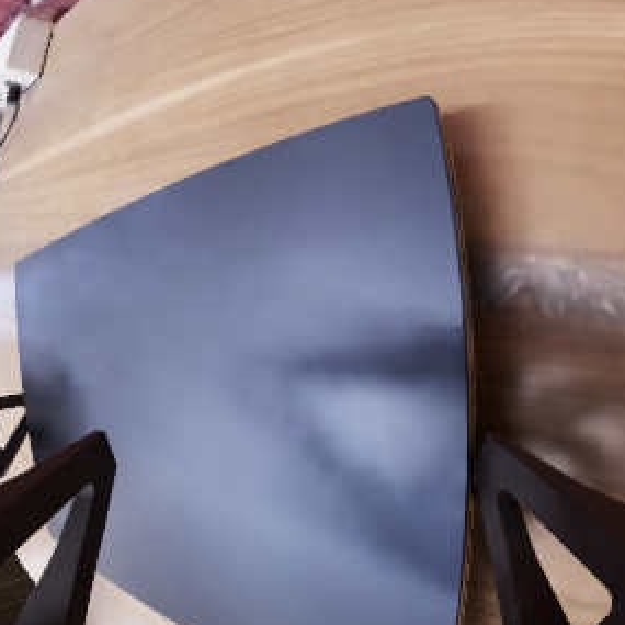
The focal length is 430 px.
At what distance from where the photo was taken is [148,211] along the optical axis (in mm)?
169

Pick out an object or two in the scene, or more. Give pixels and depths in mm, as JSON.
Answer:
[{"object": "closed laptop", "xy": [319, 292], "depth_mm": 126}, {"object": "white power outlet box", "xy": [29, 31], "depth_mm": 318}]

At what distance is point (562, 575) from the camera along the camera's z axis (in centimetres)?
11.6

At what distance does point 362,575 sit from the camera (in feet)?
0.392

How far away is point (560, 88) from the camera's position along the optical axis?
0.114 meters

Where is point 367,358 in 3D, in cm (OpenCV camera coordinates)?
(1.5, 1.3, 11.8)

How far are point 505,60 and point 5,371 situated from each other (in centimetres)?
53.0

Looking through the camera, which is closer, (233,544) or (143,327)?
(233,544)

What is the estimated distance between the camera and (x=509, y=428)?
130 millimetres

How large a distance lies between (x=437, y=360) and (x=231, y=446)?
0.265 feet

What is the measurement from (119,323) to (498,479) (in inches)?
6.46

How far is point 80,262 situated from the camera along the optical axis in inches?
7.98

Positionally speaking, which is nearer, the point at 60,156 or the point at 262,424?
the point at 262,424

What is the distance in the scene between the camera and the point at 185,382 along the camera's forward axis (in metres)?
0.159

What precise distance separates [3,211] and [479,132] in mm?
498

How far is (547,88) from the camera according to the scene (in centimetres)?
11.7

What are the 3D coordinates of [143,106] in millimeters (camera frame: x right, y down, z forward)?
(-105, -130, 236)

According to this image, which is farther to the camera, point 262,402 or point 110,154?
point 110,154
